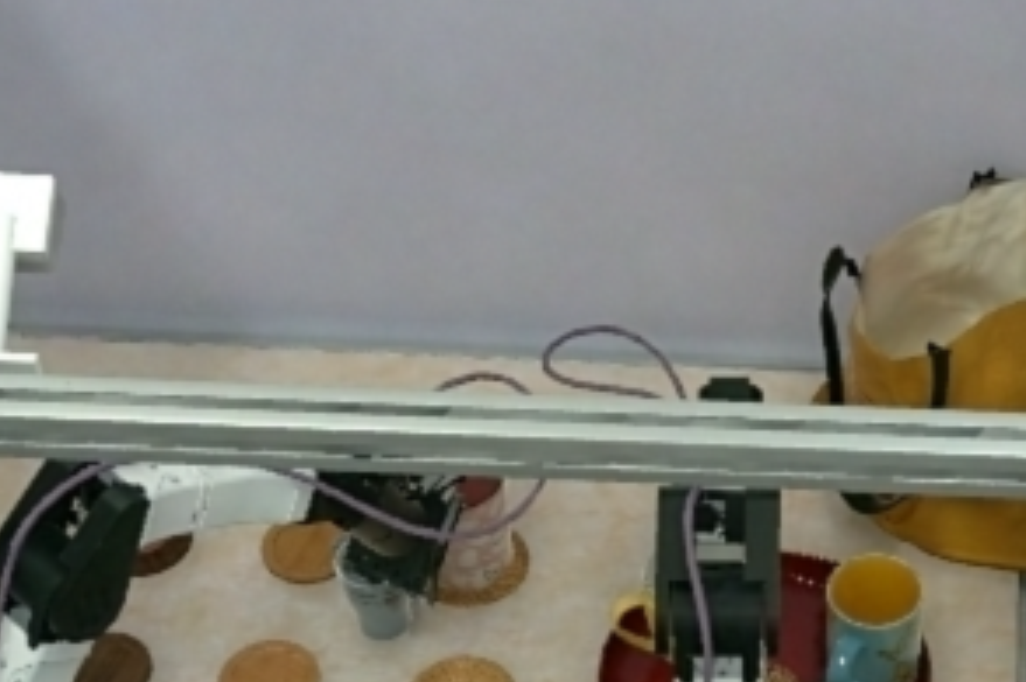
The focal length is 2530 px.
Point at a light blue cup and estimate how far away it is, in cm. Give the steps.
Position in the image: (870, 599)
Edges: (826, 629), (920, 629)
Span in the image = 920 − 826 = 94 px
Real span ≈ 8.3 cm
Distance = focal length × real span ÷ span in the image = 2530 × 8.3 ÷ 94 = 223.4 cm
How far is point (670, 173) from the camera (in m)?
2.443
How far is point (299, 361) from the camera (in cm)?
258.7
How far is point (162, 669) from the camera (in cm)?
231.8
